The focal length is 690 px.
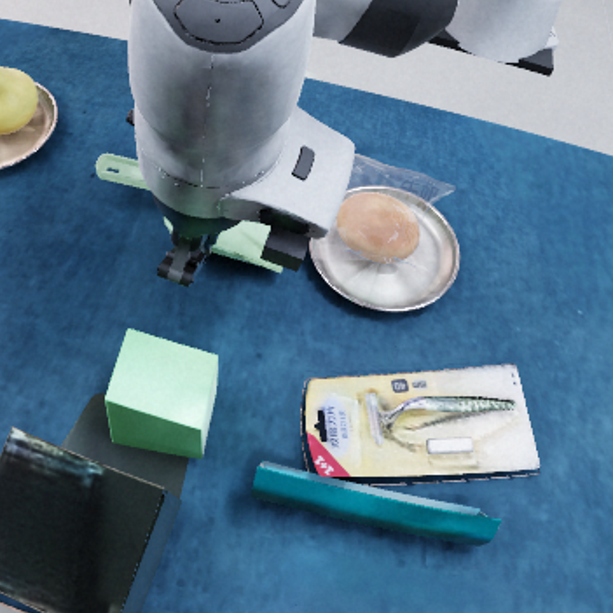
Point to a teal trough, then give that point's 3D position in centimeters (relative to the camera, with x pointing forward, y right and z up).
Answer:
(482,528), at (45.8, 12.1, -15.7)

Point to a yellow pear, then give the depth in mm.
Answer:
(7,100), 608 mm

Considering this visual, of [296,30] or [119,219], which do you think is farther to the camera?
[119,219]

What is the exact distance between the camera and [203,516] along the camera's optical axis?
49.4 centimetres

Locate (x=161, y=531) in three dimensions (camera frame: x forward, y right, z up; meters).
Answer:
(0.444, -0.096, -0.154)

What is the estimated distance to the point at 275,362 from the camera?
56.4 centimetres

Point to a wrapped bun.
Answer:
(381, 201)

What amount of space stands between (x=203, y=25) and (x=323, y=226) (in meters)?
0.166

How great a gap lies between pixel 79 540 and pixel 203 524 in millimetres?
118

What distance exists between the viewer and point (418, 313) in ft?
1.972

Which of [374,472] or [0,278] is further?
[0,278]

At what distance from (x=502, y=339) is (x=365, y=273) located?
0.444 feet

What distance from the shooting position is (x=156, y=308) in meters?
0.576

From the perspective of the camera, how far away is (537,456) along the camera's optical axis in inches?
20.99

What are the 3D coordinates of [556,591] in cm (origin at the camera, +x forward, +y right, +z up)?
(48.6, 19.0, -22.7)

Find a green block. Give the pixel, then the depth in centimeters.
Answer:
(182, 392), 46.6 centimeters

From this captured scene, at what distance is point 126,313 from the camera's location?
0.570 meters

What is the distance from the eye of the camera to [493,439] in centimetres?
53.8

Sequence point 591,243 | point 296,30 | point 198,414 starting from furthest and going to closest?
1. point 591,243
2. point 198,414
3. point 296,30

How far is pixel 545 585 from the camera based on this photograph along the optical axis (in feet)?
1.600

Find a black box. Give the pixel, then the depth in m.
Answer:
(79, 540), 0.391 m

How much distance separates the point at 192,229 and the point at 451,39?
50.8 centimetres

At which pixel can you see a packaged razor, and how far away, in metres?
(425, 413), 0.545 metres
